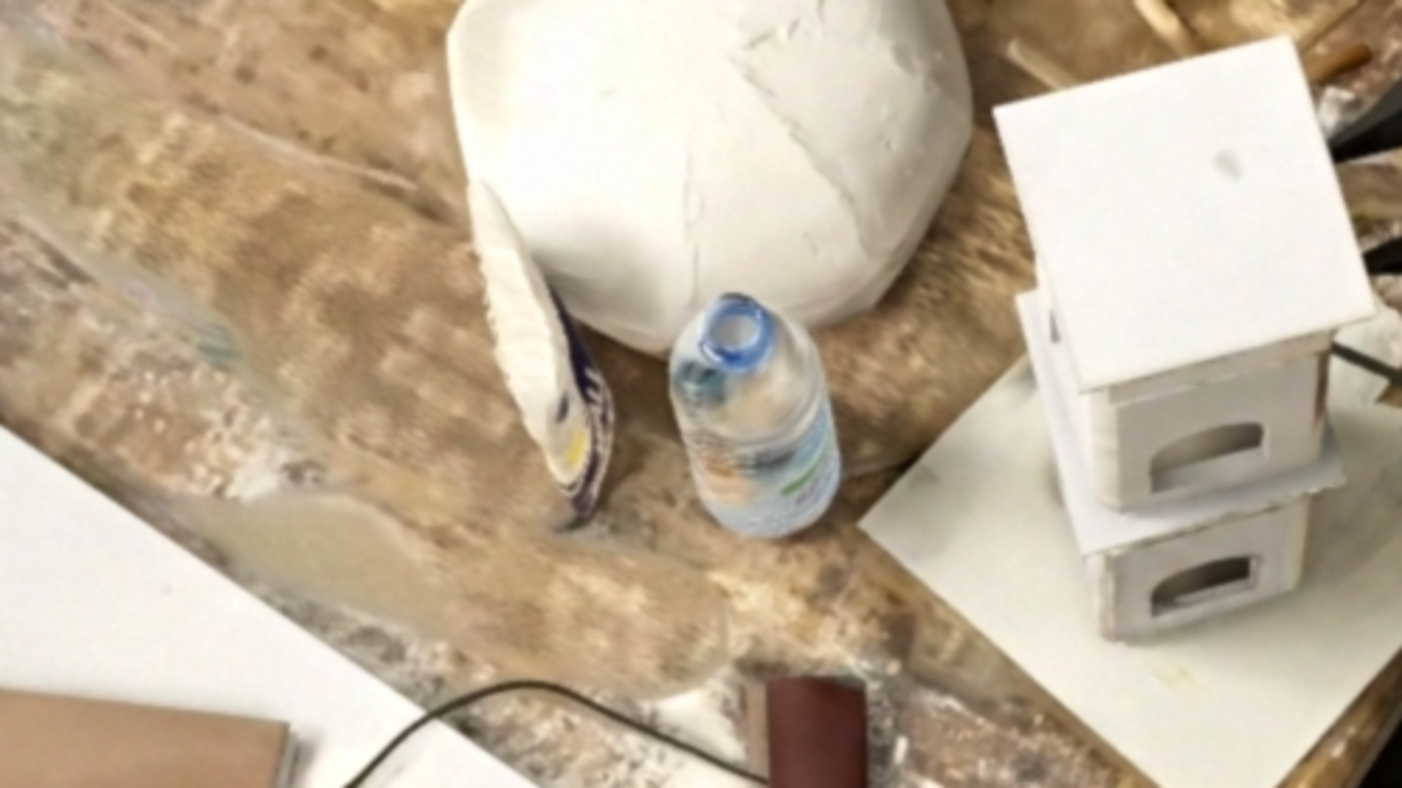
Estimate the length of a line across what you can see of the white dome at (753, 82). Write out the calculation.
True span ≈ 24.2 cm
Edges: (458, 140), (959, 42)
Span in the image = √((959 − 458)² + (140 − 42)²) = 510 px
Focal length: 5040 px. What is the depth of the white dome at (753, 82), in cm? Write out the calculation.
Distance from the camera = focal length × true span ÷ span in the image = 5040 × 24.2 ÷ 510 = 239.2 cm
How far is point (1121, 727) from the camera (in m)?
2.377
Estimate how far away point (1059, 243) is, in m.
2.017
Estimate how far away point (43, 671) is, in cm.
234.1
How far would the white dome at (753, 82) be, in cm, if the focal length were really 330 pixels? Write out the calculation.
Distance from the camera = focal length × true span ÷ span in the image = 330 × 24.2 ÷ 510 = 15.7 cm
